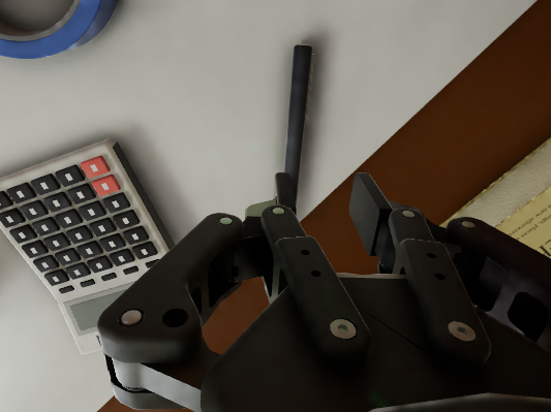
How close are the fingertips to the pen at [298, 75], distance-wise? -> roughly 6.5 cm
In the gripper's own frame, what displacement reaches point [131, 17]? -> left: 9.4 cm, up: 7.2 cm and forward: 5.6 cm
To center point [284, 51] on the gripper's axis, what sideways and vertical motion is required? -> left: 1.5 cm and up: 5.5 cm
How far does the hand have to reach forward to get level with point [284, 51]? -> roughly 5.7 cm
